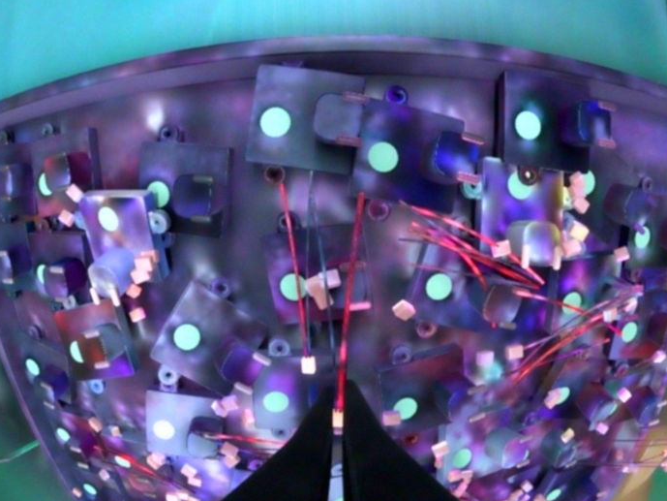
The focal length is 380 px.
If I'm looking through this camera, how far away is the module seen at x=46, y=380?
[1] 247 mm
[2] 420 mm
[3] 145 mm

[3]

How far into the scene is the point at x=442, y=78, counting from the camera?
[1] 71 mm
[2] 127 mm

[2]

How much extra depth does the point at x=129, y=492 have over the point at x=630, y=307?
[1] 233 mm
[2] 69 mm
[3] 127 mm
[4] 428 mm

[2]

